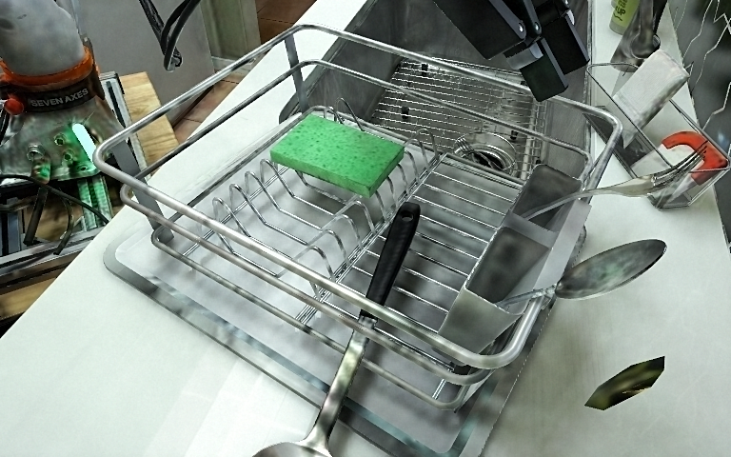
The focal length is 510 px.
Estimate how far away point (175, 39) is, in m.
0.34
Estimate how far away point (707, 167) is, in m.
0.55
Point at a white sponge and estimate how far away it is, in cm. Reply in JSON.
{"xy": [651, 79], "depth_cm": 62.3}
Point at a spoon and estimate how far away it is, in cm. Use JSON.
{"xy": [585, 276], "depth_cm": 31.1}
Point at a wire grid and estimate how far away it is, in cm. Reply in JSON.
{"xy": [405, 111], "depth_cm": 110.6}
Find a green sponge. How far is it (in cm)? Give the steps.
Location: (365, 152)
Endpoints: (286, 134), (390, 173)
Span in pixels = √((390 − 286)² + (173 − 134)²) = 111 px
Real span ≈ 12.1 cm
Depth = focal length × real span / span in pixels = 510 × 12.1 / 111 = 55.6 cm
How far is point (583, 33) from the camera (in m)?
0.98
